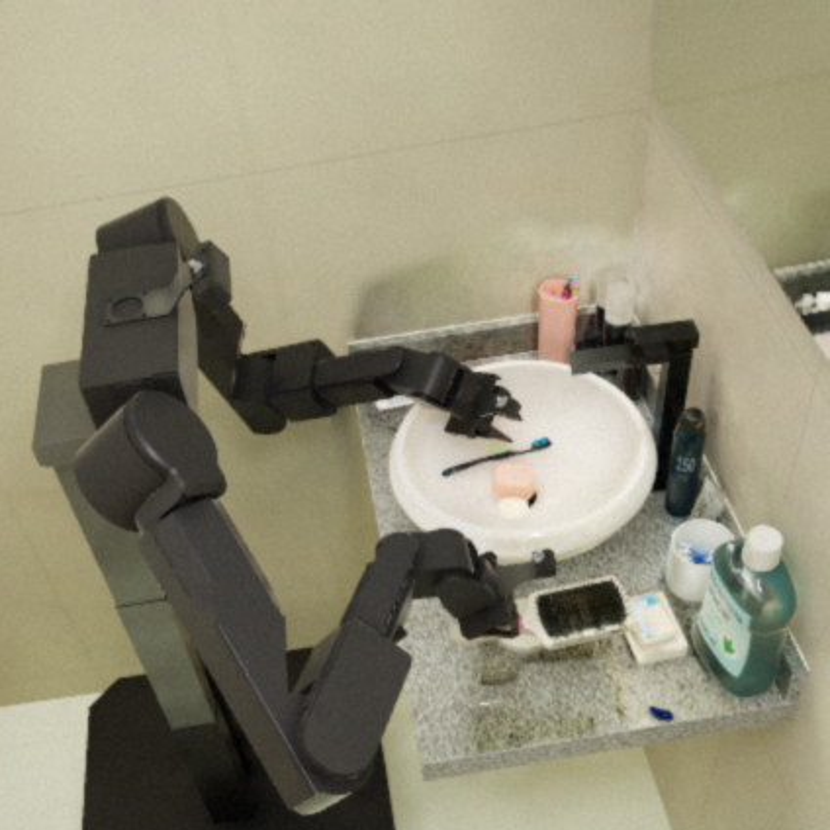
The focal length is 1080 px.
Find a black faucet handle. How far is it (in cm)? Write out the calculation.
Pixel: (682, 335)
Edge pixels: (636, 340), (698, 333)
Size in the image = √((698 - 636)² + (340 - 333)²) = 62 px
Physical size ≈ 8.2 cm
Depth = focal length · physical size / size in the image = 1080 · 8.2 / 62 = 142.8 cm
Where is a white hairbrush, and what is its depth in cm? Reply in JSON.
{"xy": [547, 613], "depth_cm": 137.8}
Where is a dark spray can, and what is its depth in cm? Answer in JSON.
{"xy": [678, 480], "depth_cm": 155.8}
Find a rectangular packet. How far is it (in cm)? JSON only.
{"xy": [662, 625], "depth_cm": 144.4}
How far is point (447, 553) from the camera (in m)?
1.240
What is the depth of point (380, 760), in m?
2.118
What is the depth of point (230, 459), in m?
2.070
